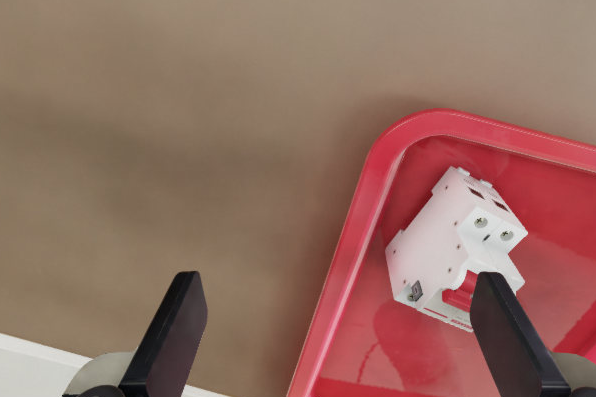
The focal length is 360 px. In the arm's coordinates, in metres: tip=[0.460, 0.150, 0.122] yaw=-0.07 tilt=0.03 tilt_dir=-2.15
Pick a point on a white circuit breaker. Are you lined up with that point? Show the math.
White circuit breaker: at (435, 276)
Going straight down, the gripper lands at: (333, 144)
Gap right in the image ≈ 0.055 m
Gap up in the image ≈ -0.048 m
Image right, in the arm's axes = (cos(yaw), sin(yaw)) = (cos(-0.07), sin(-0.07)) = (0.998, -0.070)
Image up, in the arm's axes = (-sin(yaw), cos(yaw)) = (0.070, 0.998)
Move = gap right × image right + gap up × image up = 0.055 × (0.998, -0.070) + (-0.048) × (0.070, 0.998) = (0.052, -0.052) m
New position = tip + move = (0.460, 0.150) + (0.052, -0.052) = (0.512, 0.098) m
Distance to move = √(0.052² + (-0.052)²) = 0.074 m
Lined up (within 0.02 m)? 0.074 ≥ 0.02, so no
